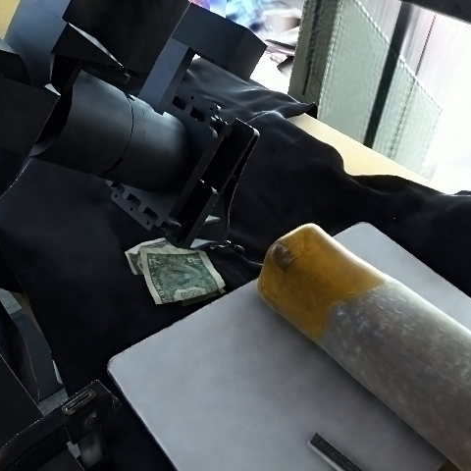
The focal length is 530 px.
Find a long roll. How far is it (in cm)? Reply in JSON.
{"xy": [406, 340], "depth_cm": 35.7}
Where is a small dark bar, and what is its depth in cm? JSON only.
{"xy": [323, 447], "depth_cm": 35.5}
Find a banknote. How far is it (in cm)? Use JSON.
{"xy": [187, 282], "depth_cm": 46.8}
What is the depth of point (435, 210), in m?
0.53
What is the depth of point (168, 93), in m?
0.34
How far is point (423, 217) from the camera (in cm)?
52.8
